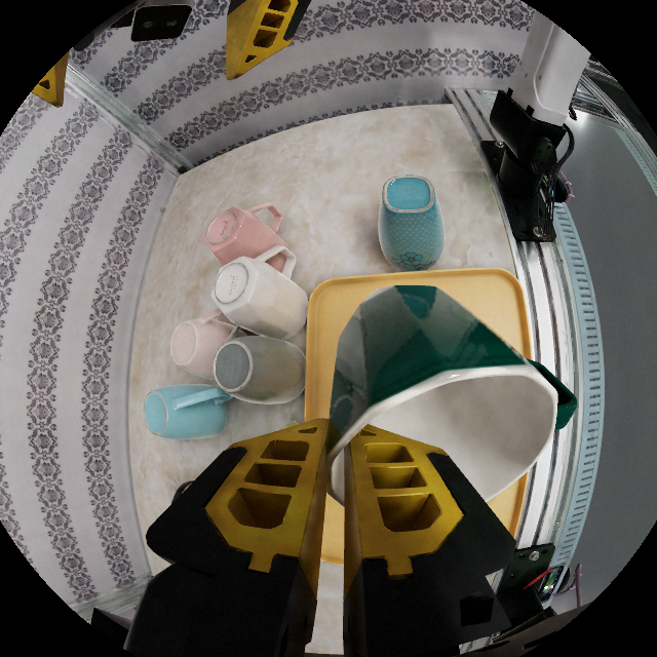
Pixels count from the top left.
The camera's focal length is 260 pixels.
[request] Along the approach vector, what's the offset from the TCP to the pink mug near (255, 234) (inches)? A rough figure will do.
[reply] 9 in forward.
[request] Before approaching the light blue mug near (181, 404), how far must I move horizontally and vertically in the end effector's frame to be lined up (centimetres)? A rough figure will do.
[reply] The in-plane displacement from the gripper axis to the light blue mug near (181, 404) amounts to 19 cm to the left and 13 cm down.
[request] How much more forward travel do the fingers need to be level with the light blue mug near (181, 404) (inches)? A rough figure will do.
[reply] 5 in from the fingertips.
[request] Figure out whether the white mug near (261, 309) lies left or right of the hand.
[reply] From what I can see, left.
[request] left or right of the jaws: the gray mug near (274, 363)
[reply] The answer is left.
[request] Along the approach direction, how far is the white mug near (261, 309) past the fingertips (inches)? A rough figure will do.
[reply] Estimated 7 in.
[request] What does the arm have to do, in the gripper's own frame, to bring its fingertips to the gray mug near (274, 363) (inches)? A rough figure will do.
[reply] It's 3 in to the left, 3 in down and 6 in forward.
